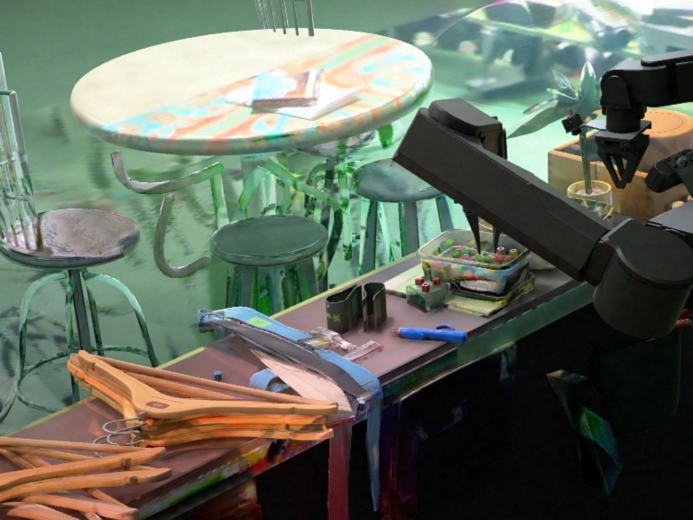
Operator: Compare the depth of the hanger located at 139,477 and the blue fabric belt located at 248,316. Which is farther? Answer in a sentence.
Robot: The blue fabric belt is deeper.
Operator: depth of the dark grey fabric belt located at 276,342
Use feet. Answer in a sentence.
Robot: Its depth is about 9.9 ft.
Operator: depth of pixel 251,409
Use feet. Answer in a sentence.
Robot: Its depth is about 9.1 ft.
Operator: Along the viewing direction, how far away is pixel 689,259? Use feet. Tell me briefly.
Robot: About 8.8 ft.
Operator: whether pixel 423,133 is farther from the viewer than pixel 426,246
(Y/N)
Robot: N
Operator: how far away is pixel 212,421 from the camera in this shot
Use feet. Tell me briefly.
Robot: Maybe 9.2 ft.
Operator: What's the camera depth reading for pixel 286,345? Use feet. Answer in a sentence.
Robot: It's 9.9 ft away.
